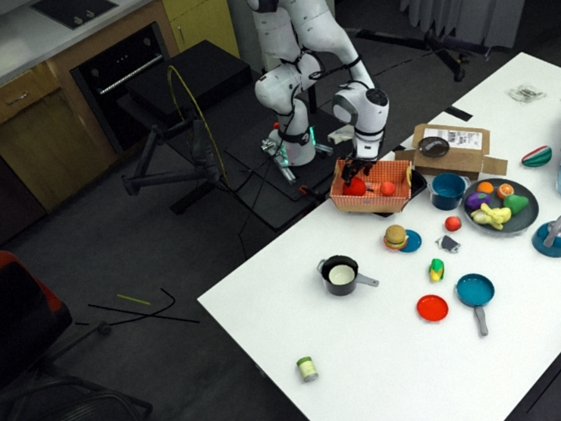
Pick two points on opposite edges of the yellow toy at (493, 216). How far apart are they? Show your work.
Physical size ≈ 11.8 cm
Edge pixels: (472, 212), (508, 219)
Size in pixels = √((508 − 472)² + (219 − 212)²) = 37 px
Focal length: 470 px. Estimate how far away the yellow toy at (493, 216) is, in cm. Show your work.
Depth = focal length × physical size ÷ size in pixels = 470 × 11.8 ÷ 37 = 149.9 cm
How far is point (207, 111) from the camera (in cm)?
220.0
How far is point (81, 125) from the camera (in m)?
2.735
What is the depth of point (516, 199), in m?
1.593
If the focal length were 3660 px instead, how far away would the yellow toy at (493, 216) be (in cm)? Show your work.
Depth = focal length × physical size ÷ size in pixels = 3660 × 11.8 ÷ 37 = 1167.2 cm
